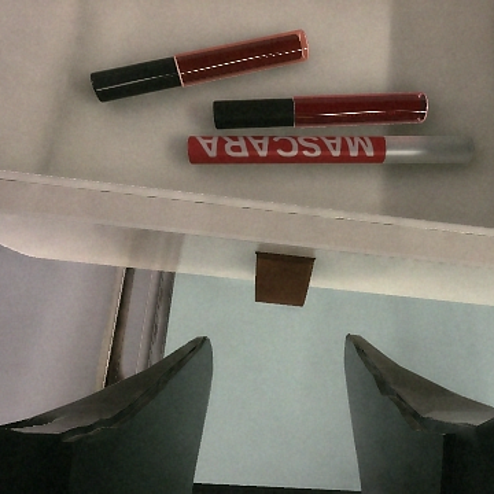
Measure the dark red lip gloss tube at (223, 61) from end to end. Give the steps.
Real span ≈ 6.5 cm
Endpoints: (177, 71), (308, 44)
Span in the image = √((308 − 177)² + (71 − 44)²) = 134 px
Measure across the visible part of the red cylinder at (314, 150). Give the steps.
Real span ≈ 9.1 cm
Endpoints: (187, 150), (385, 150)
Span in the image = 385 − 187 = 198 px
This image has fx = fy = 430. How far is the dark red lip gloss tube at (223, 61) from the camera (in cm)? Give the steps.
Distance from the camera = focal length × real span / span in the image = 430 × 6.5 / 134 = 20.9 cm
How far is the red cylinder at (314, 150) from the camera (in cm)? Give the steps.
Distance from the camera = focal length × real span / span in the image = 430 × 9.1 / 198 = 19.8 cm
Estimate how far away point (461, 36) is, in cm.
24.0
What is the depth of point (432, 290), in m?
0.19
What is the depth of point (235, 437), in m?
0.33
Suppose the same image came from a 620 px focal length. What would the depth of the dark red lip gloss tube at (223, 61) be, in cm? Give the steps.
Distance from the camera = focal length × real span / span in the image = 620 × 6.5 / 134 = 30.1 cm
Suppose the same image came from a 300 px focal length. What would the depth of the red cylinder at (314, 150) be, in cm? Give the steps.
Distance from the camera = focal length × real span / span in the image = 300 × 9.1 / 198 = 13.8 cm
